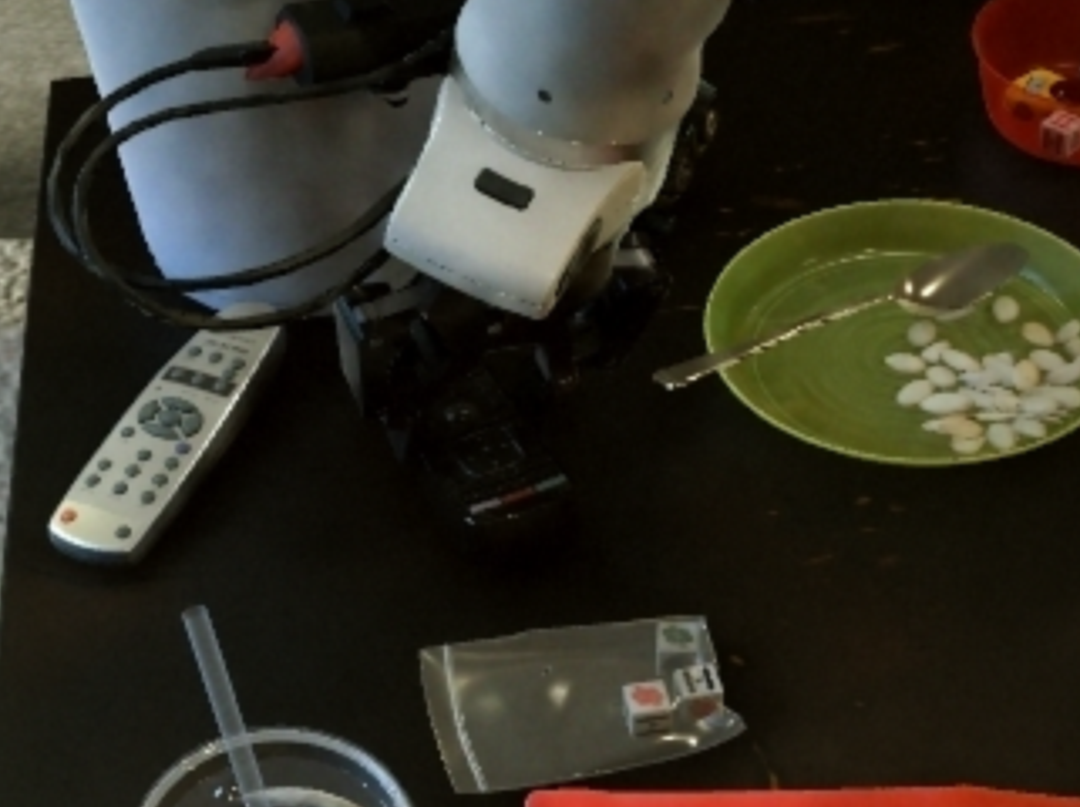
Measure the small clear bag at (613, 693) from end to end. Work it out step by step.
Actual size ≈ 11.0 cm
Opposite edges: (434, 726), (715, 675)
Size in pixels = √((715 − 434)² + (726 − 675)²) = 286 px
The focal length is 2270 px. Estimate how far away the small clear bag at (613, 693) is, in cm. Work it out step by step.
Depth = focal length × actual size / size in pixels = 2270 × 11.0 / 286 = 87.3 cm
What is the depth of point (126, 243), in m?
1.161
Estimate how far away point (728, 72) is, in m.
1.220
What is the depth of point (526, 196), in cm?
78.6
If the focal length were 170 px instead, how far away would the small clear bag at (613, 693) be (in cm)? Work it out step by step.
Depth = focal length × actual size / size in pixels = 170 × 11.0 / 286 = 6.5 cm
